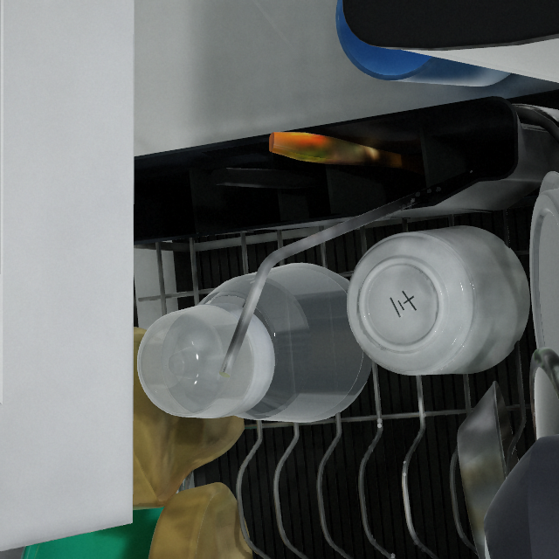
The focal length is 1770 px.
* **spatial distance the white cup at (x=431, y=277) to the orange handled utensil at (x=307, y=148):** 9.5 cm.
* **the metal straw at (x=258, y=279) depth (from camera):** 87.3 cm.
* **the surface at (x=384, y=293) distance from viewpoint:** 96.4 cm.
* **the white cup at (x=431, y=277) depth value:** 94.7 cm.
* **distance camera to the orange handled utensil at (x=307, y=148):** 94.1 cm.
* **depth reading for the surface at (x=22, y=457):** 71.6 cm.
